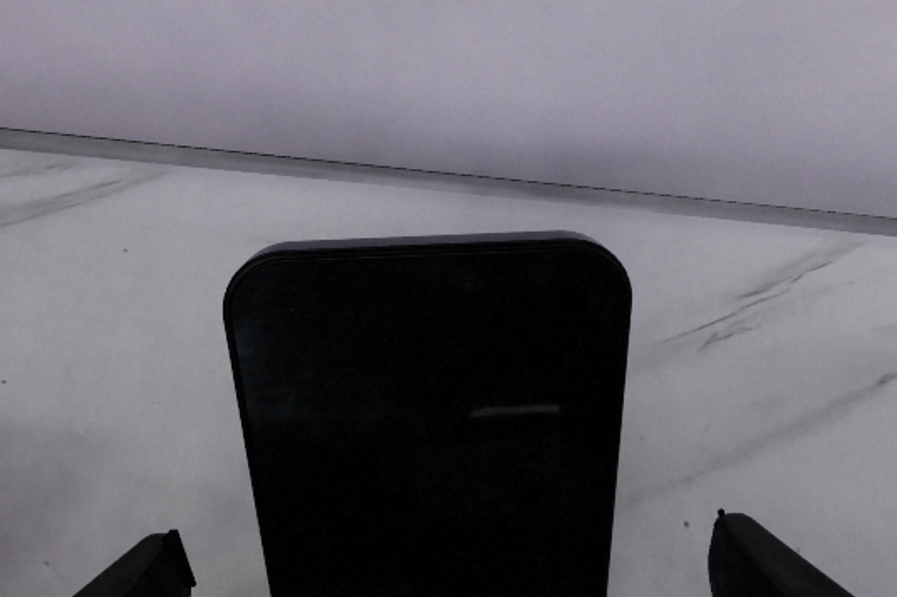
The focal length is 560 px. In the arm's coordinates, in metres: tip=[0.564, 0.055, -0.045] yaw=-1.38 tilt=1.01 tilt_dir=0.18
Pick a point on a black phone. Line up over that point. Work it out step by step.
Black phone: pixel (389, 425)
Where the gripper would land: (444, 561)
Error right in the picture ≈ -0.009 m
Error up in the picture ≈ 0.021 m
Picture right, in the arm's axes = (cos(yaw), sin(yaw)) = (cos(-1.38), sin(-1.38)) = (0.190, -0.982)
Picture up, in the arm's axes = (-sin(yaw), cos(yaw)) = (0.982, 0.190)
Move = error right × picture right + error up × picture up = -0.009 × (0.190, -0.982) + 0.021 × (0.982, 0.190) = (0.019, 0.013) m
New position = tip + move = (0.564, 0.055) + (0.019, 0.013) = (0.583, 0.068) m
Length of the move = √(0.019² + 0.013²) = 0.023 m
Already lined up (within 0.02 m)? 0.023 ≥ 0.02, so no
